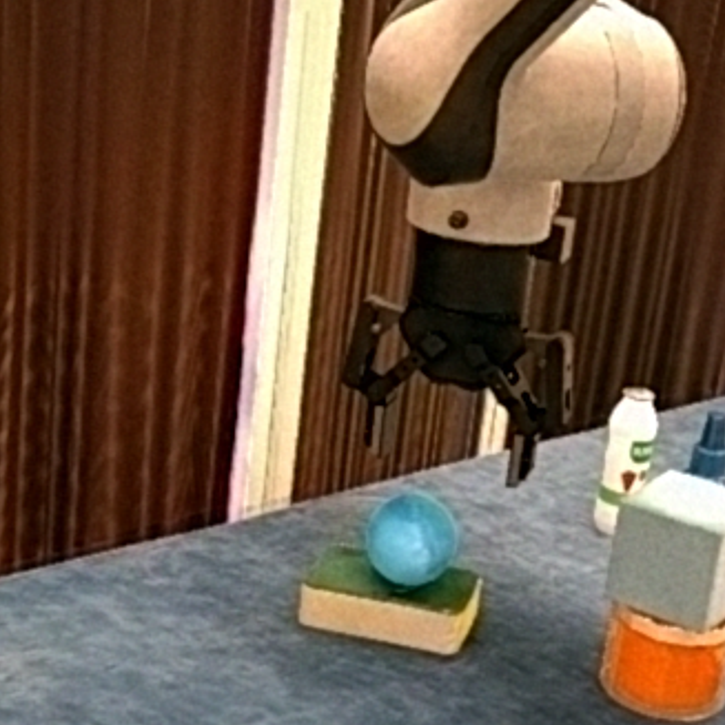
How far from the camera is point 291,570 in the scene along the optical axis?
113.5 cm

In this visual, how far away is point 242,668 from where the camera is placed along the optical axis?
1.00m

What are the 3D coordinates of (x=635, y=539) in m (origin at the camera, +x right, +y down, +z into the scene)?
(0.169, 0.110, 0.967)

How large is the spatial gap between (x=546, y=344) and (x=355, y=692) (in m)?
0.25

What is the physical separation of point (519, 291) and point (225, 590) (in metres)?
0.30

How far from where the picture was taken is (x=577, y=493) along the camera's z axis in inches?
52.21

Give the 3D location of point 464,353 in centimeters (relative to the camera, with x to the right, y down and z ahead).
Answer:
(6.4, -0.5, 99.6)

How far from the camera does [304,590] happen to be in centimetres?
105.2

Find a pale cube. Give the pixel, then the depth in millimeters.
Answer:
(675, 575), 955 millimeters

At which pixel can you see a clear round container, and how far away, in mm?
(672, 683), 973 mm

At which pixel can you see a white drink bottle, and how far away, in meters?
(619,466), 1.223 meters

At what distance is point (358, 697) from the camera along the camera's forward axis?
97.6 cm

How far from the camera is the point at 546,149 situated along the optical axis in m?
0.83

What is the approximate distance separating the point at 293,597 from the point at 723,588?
303mm

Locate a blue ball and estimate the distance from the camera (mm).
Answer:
(413, 553), 1033 mm

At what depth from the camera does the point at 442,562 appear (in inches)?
41.09

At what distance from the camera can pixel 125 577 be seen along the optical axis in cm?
110.1
